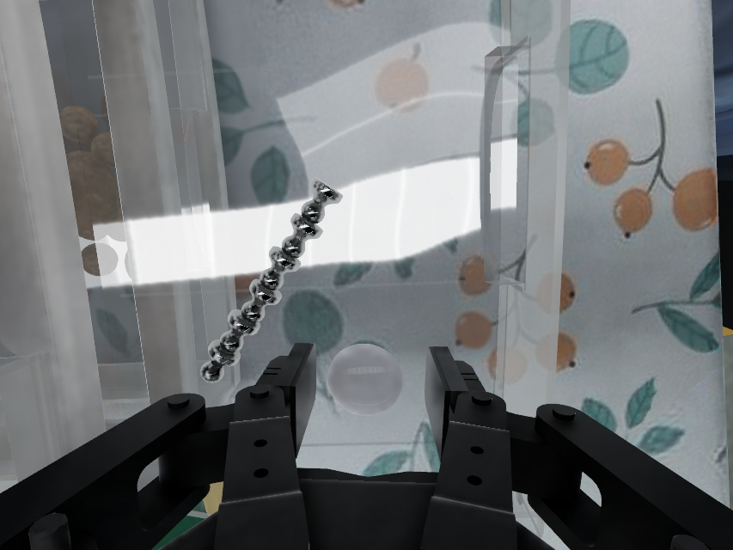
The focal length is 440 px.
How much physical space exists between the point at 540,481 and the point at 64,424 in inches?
4.46

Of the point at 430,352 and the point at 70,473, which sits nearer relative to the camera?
the point at 70,473

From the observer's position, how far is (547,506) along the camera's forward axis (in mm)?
103

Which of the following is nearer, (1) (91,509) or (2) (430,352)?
(1) (91,509)

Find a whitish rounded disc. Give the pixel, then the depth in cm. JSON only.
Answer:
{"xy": [368, 373], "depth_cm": 15.2}

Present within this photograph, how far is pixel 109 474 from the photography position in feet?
0.269

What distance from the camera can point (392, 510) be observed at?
75 millimetres

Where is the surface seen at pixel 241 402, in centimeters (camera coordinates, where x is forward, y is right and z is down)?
(10.8, -3.1, 3.1)

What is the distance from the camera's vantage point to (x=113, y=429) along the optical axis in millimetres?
96

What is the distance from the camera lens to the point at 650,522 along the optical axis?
0.252 ft

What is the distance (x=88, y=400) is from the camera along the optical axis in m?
0.112

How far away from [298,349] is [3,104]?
0.318ft

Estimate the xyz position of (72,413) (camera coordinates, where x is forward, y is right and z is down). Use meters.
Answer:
(0.107, -0.071, 0.034)

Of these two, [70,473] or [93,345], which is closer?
[70,473]

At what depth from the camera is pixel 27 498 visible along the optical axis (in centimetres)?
7.5

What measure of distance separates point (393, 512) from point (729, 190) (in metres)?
0.438

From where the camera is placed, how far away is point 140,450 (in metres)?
0.089

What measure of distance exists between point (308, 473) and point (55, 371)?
6.5 cm
